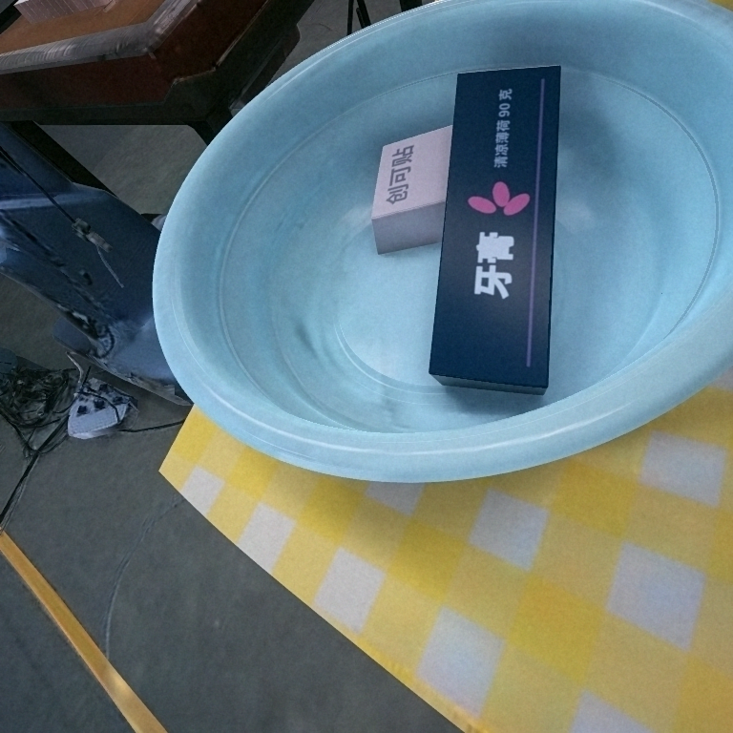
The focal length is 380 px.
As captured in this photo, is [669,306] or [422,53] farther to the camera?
[422,53]

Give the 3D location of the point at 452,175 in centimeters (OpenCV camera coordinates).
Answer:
(4.3, -9.5, 18.6)

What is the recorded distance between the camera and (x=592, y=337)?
184 millimetres

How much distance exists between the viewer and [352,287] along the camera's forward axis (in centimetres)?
25.2

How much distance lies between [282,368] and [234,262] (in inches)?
2.70

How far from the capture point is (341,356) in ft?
0.763

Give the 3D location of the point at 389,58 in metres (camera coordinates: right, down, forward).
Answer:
(0.014, -0.182, 0.222)

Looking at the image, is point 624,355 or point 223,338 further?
point 223,338

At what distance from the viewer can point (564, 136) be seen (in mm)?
217

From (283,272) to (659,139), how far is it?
0.211 metres

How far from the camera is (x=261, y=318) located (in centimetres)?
22.6

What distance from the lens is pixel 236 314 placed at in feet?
0.669

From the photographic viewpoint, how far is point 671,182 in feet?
0.543

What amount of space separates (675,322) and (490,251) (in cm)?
7.6

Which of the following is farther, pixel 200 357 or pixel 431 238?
pixel 431 238

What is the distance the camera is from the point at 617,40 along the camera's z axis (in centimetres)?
17.1

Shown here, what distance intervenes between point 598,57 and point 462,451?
8.30 inches
